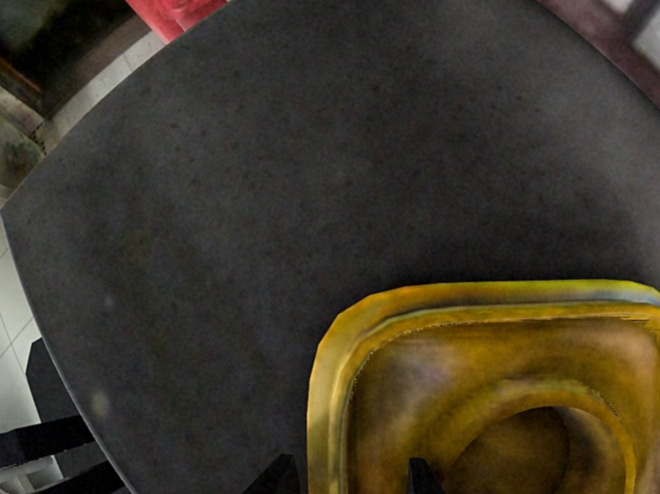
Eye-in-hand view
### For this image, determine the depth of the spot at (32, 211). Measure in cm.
14.1 cm

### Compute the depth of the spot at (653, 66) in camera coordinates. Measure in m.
0.104 m

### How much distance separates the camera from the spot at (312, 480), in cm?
8.5 cm

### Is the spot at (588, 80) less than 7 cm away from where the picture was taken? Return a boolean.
False

